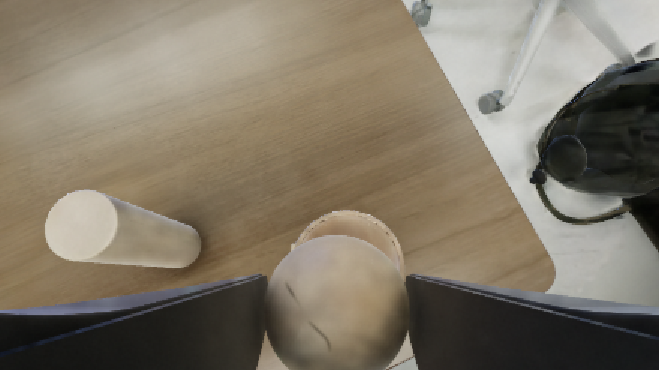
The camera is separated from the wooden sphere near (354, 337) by 7 centimetres.
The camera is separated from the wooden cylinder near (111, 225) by 13 centimetres.
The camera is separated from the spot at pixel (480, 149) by 24 centimetres.
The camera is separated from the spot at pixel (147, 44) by 26 centimetres.
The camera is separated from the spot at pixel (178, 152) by 24 centimetres.
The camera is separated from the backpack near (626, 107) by 86 centimetres.
